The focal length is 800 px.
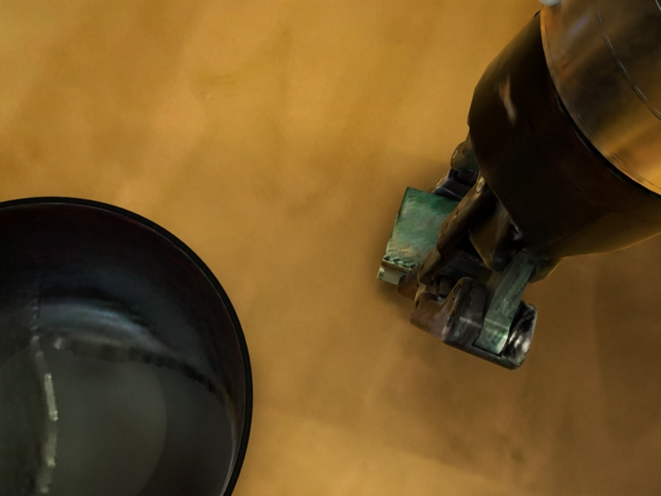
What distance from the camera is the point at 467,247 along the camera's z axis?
299mm

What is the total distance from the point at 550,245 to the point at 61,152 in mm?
266

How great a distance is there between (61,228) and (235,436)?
0.12 meters

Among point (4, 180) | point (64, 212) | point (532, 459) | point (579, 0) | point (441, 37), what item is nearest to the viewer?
point (579, 0)

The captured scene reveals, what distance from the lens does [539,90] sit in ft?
0.68

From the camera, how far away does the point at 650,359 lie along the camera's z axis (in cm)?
37.8

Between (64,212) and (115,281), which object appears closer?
(64,212)

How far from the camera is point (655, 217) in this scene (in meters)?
0.21

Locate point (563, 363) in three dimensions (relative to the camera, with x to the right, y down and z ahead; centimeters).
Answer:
(10.9, 5.4, 37.6)

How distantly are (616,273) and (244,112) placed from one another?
8.02 inches

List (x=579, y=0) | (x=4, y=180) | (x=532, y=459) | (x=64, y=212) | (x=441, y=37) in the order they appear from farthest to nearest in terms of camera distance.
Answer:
(x=441, y=37) > (x=4, y=180) > (x=532, y=459) > (x=64, y=212) > (x=579, y=0)

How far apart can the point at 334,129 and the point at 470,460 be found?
0.582 ft

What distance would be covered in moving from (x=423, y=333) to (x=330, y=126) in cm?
11.8

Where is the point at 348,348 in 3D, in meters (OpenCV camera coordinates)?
(0.008, 0.047, 0.376)

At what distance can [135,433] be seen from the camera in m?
0.36

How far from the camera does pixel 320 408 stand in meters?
0.37

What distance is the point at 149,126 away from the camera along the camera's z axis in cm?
41.5

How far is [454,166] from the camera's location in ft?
1.11

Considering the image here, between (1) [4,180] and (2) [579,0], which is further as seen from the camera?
(1) [4,180]

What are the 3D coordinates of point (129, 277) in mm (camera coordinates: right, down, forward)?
(-90, 13, 362)

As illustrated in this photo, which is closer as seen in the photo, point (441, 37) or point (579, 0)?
point (579, 0)

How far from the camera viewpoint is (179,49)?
0.43 m

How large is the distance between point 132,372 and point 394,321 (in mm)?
123
